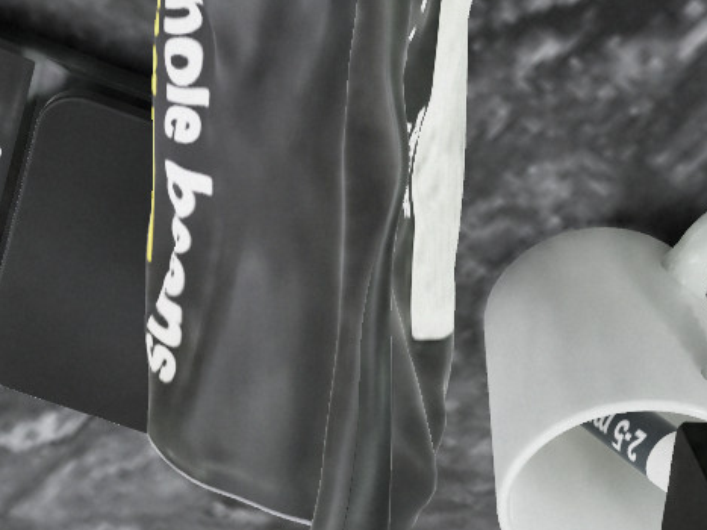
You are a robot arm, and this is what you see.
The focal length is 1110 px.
Is the black packet seen at (333,429) nearer the camera than the spot at (59,288) is?
yes
Estimate depth: the spot at (194,367).
8.5 inches
How far away does the spot at (294,264) sit from the point where this was shot?
7.8 inches
Which sits further from the lens, the spot at (61,303) or the spot at (394,132)?
the spot at (61,303)
Please report the distance between the lens and the spot at (689,236).
14.5 inches
Let me know the depth of the spot at (621,421).
13.9 inches
Distance between the spot at (689,236) and the black packet seen at (333,429) please
9.6 inches
